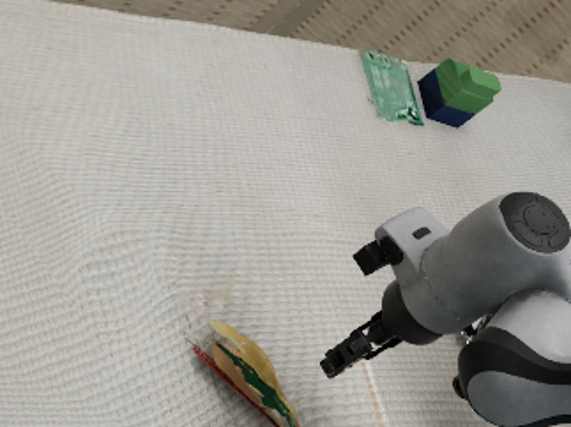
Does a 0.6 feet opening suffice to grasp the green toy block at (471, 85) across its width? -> yes
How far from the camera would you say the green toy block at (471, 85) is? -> 7.3 feet
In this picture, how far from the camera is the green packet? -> 7.3 feet
